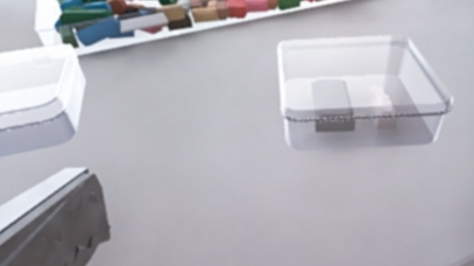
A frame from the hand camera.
For the fingers to line up with the empty clear small box located at [14, 86], the hand should shift 10 cm to the left.
Moving straight along its axis, the tool tip reaches the level of the small clear plastic box located at [393, 111] after 5 cm.
You point straight at the small clear plastic box located at [393, 111] after moving 3 cm to the right and 1 cm up.
Relative to where the jaws point in the wrist view, the empty clear small box located at [14, 86] is 1 cm up.
Pixel [158, 20] lies roughly 16 cm from the fingertips.
